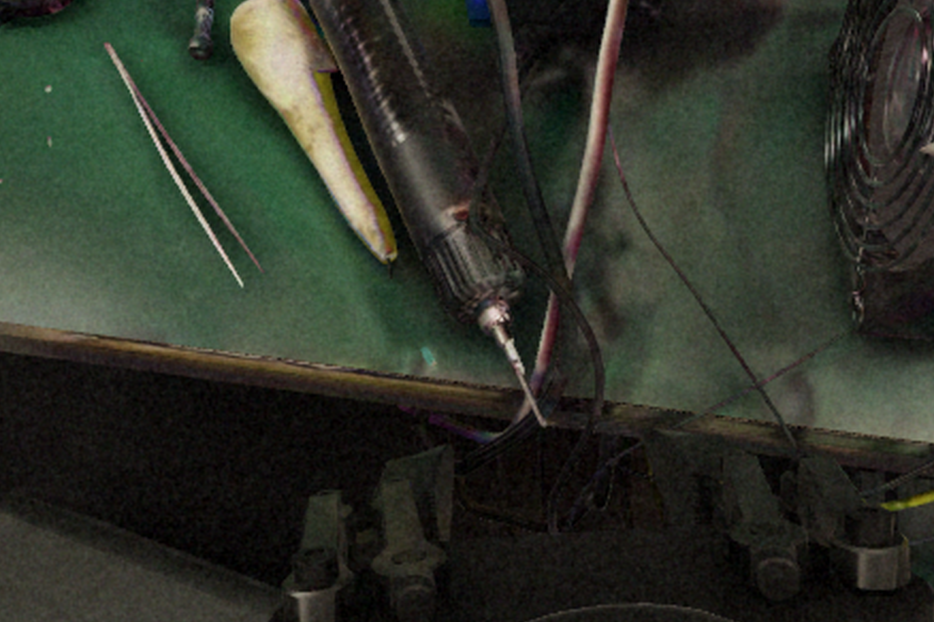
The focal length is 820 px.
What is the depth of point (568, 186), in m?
0.33
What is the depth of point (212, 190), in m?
0.34
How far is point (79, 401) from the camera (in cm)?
108.9
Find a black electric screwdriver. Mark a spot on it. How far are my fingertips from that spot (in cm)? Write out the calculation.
Where the fingertips would meet: at (548, 446), depth ≈ 23.1 cm
Black electric screwdriver: at (399, 111), depth ≈ 30.1 cm
Ahead = object depth − fingertip depth = 30.1 − 23.1 = 7.0 cm
Right of the fingertips ≈ -4.9 cm
Down from the fingertips ≈ -11.0 cm
Straight-line distance = √(ahead² + right² + down²) = √(7.0² + (-4.9)² + (-11.0)²) = 13.9 cm
